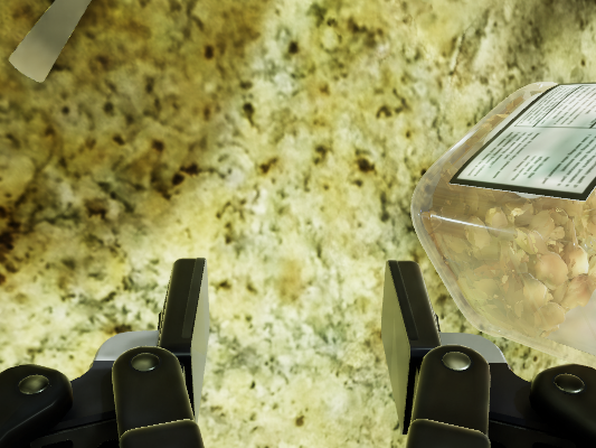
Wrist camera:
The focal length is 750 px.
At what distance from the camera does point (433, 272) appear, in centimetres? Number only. 42.5
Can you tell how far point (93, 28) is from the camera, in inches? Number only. 12.6
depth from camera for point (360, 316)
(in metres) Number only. 0.406
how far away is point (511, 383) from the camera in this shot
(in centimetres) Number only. 13.7
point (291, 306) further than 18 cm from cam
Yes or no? yes
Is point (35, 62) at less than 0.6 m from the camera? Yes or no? yes
